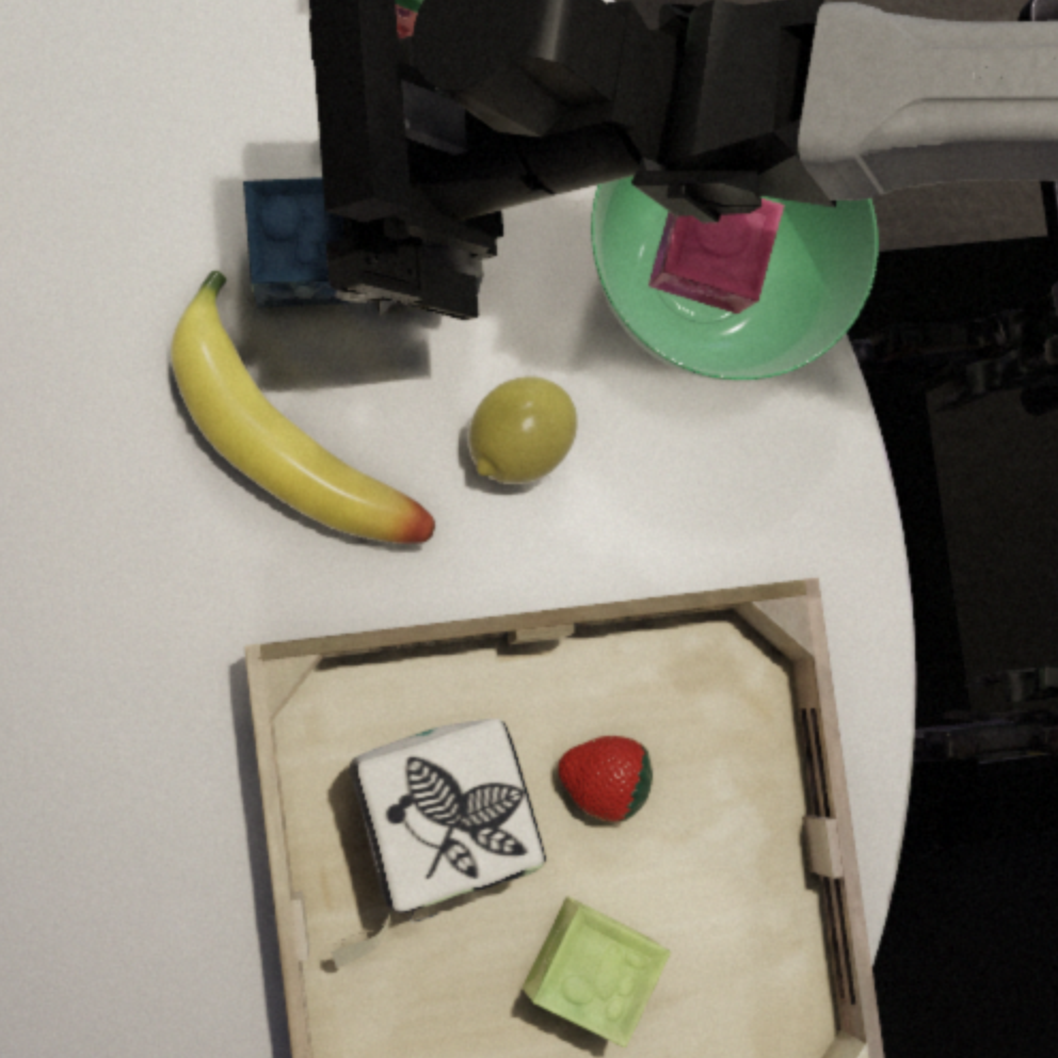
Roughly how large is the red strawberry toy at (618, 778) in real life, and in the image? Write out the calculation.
Real size ≈ 4.9 cm
Edges: (559, 778), (652, 778)
Apparent size = 652 - 559 = 93 px
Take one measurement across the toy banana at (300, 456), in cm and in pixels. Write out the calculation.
Real size ≈ 15.2 cm
Edges: (180, 318), (373, 539)
Apparent size = √((373 - 180)² + (539 - 318)²) = 293 px
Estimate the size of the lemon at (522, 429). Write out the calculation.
Real size ≈ 5.7 cm
Edges: (522, 375), (522, 484)
Apparent size = 484 - 375 = 109 px
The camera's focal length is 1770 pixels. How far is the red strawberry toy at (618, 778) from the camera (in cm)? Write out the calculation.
Distance = focal length × real size / apparent size = 1770 × 4.9 / 93 = 93.3 cm
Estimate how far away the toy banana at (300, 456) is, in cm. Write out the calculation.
Distance = focal length × real size / apparent size = 1770 × 15.2 / 293 = 91.8 cm
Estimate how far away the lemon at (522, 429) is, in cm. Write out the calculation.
Distance = focal length × real size / apparent size = 1770 × 5.7 / 109 = 92.6 cm
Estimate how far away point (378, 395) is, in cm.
95.7
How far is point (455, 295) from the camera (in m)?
0.843
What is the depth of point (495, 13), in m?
0.683
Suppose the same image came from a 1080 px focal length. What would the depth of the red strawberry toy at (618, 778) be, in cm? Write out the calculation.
Distance = focal length × real size / apparent size = 1080 × 4.9 / 93 = 56.9 cm
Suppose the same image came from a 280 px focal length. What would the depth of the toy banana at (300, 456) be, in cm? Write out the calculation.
Distance = focal length × real size / apparent size = 280 × 15.2 / 293 = 14.5 cm
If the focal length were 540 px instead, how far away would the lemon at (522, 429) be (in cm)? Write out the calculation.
Distance = focal length × real size / apparent size = 540 × 5.7 / 109 = 28.2 cm
